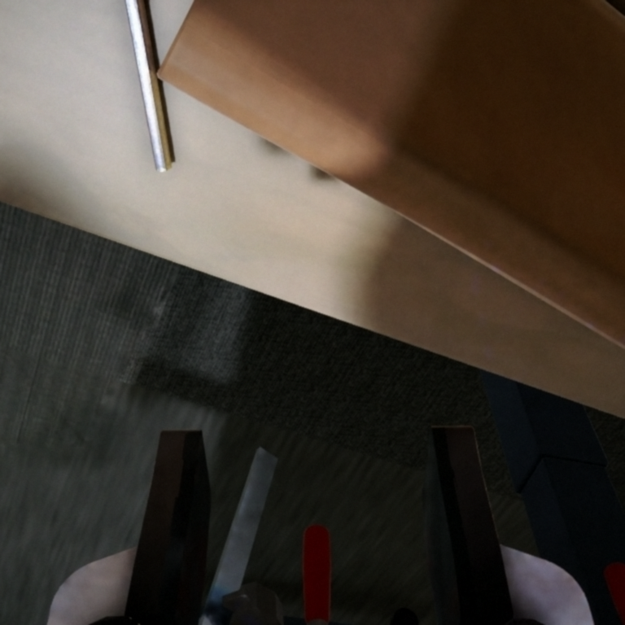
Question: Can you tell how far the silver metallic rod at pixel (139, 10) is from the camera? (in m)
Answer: 0.169 meters

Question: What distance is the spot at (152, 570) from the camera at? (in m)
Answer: 0.105 meters

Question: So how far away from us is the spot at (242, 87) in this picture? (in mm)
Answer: 119 millimeters

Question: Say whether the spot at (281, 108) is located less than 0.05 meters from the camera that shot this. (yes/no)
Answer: no

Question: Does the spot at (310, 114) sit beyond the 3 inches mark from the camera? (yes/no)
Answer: yes

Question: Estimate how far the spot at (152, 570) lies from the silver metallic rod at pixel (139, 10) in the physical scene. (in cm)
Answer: 12.8 centimeters

